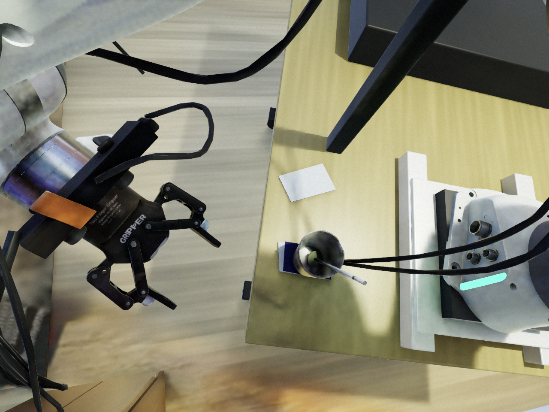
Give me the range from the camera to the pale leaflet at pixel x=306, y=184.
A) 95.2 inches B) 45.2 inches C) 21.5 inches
C
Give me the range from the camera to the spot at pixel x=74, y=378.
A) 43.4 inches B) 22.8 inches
A
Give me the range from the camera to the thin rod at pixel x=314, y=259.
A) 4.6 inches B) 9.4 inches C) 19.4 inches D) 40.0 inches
C
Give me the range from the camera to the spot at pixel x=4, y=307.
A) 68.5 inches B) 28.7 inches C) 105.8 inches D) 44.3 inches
D
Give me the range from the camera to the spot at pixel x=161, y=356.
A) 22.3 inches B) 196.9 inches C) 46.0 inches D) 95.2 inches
C
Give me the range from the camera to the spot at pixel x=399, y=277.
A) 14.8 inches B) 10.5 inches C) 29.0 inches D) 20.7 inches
D
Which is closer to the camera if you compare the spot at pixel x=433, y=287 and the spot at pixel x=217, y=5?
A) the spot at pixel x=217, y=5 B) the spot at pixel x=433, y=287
B
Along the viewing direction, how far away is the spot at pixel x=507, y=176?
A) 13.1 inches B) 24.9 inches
B
